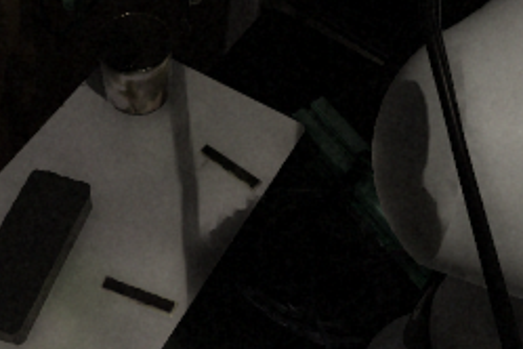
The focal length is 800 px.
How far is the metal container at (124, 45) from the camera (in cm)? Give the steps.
True size: about 9.1 cm
Edge pixels: (133, 12), (133, 115)
Size in pixels = 115 - 12 = 103 px
Distance from the camera = focal length * true size / size in pixels = 800 * 9.1 / 103 = 70.7 cm
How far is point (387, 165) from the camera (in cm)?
30.4
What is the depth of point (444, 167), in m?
0.278
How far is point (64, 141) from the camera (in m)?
0.695
